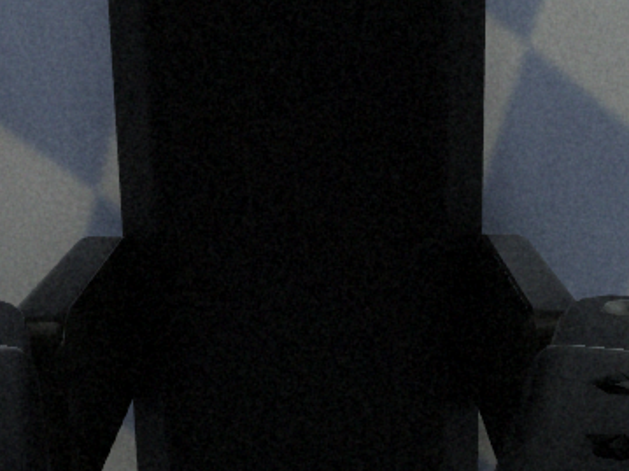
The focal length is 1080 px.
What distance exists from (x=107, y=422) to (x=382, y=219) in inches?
1.53

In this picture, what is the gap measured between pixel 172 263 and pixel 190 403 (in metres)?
0.02

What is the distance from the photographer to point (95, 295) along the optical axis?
115 millimetres

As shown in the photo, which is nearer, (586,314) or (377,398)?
(586,314)

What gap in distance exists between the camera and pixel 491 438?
12.4 centimetres

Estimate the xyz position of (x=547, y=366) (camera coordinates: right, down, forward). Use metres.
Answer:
(0.015, 0.008, 0.067)

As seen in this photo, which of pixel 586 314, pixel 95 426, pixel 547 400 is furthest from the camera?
pixel 95 426

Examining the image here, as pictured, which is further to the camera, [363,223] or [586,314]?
[363,223]

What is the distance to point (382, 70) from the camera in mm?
120

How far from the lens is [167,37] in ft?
0.39

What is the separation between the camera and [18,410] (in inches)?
2.38

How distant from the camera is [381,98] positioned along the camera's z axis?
12.1cm

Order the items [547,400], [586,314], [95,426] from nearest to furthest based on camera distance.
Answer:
[547,400]
[586,314]
[95,426]

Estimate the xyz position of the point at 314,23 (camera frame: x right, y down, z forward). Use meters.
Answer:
(0.000, -0.023, 0.119)

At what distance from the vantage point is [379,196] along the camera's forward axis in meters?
0.12

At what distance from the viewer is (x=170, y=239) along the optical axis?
12.5 centimetres

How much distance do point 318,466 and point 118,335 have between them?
0.095 ft

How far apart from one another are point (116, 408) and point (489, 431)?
44 mm

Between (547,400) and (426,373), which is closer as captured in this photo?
(547,400)

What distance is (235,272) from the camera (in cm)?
12.6

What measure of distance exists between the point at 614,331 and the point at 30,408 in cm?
4.7

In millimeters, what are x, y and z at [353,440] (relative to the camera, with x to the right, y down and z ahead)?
(5, 25, 130)

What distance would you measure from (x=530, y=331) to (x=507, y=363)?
1.3 cm
